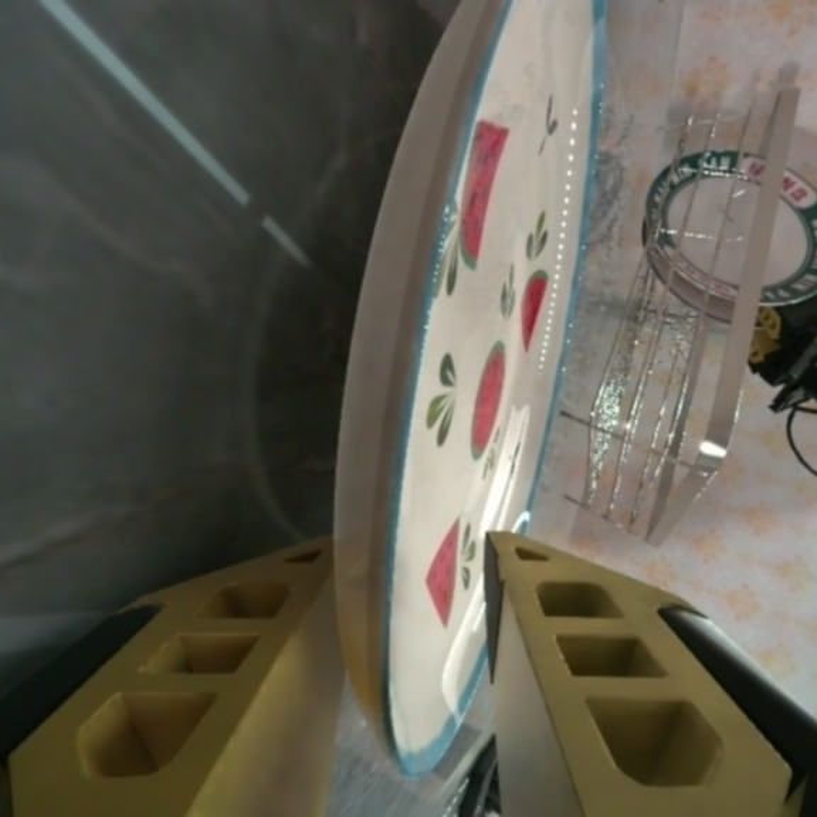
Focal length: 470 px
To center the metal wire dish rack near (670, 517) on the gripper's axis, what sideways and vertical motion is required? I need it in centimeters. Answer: It's 22.9 centimeters to the right and 22.8 centimeters down.
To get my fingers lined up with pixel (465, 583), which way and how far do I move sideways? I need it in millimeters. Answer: Roughly 16 millimeters to the right for pixel (465, 583).
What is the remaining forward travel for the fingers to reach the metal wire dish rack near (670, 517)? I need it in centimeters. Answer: About 27.1 centimeters.
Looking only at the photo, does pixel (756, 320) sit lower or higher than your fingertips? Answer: In the photo, pixel (756, 320) appears higher than the fingertips.
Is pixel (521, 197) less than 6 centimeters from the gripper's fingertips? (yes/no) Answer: No
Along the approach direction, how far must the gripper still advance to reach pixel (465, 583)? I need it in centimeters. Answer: 4.8 centimeters in the pointing direction.
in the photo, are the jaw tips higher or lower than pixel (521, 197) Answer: In the photo, the jaw tips appear lower than pixel (521, 197).
